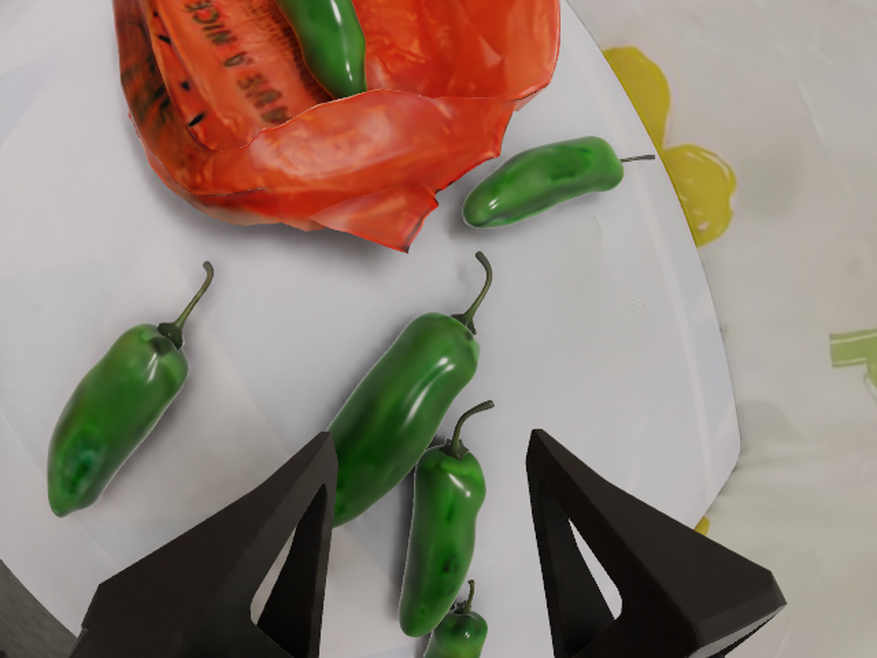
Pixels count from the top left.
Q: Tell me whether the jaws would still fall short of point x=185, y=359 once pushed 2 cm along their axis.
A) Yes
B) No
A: A)
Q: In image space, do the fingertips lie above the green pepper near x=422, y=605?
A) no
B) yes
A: B)
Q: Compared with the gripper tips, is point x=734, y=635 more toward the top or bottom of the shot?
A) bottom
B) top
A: A)
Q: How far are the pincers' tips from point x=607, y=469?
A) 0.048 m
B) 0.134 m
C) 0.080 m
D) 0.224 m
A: D)
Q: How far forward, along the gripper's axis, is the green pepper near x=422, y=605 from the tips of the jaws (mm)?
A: 6 mm
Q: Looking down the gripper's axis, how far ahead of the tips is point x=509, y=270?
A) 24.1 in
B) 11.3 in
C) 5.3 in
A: C)
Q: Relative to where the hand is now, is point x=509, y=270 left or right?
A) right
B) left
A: A)
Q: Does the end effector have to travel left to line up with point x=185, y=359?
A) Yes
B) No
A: A)
